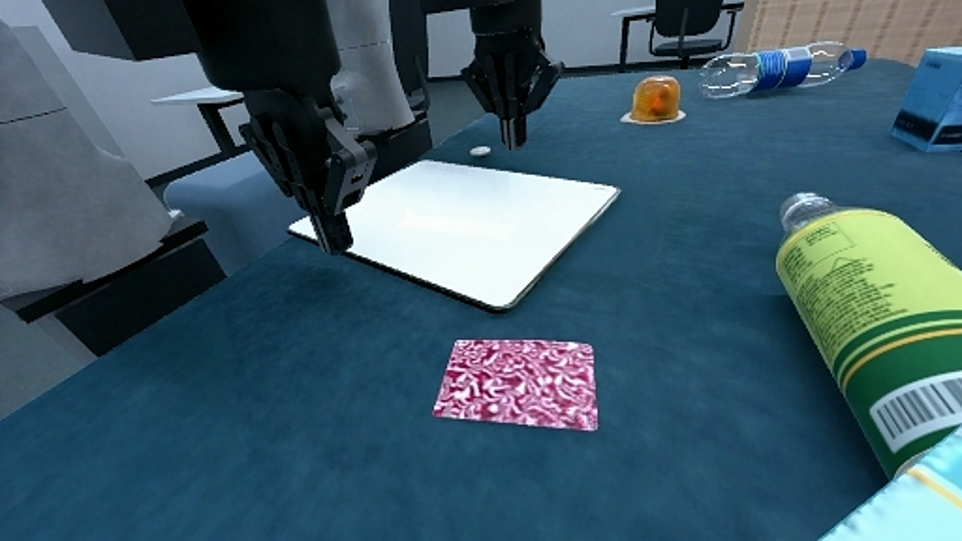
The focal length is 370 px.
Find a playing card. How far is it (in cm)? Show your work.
Location: (512, 365)
Edges: (445, 374), (595, 388)
Size in the image = √((595 - 445)² + (388 - 374)²) = 151 px
Real size ≈ 8.5 cm
Distance = focal length × real size / size in the image = 370 × 8.5 / 151 = 20.8 cm
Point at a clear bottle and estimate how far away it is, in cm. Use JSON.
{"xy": [744, 68], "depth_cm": 58.5}
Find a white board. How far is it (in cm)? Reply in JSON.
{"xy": [395, 226], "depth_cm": 38.0}
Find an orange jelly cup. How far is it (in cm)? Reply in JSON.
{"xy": [664, 98], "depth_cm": 54.9}
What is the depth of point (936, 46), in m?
0.857
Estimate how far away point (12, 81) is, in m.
0.308
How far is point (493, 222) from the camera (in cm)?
35.9
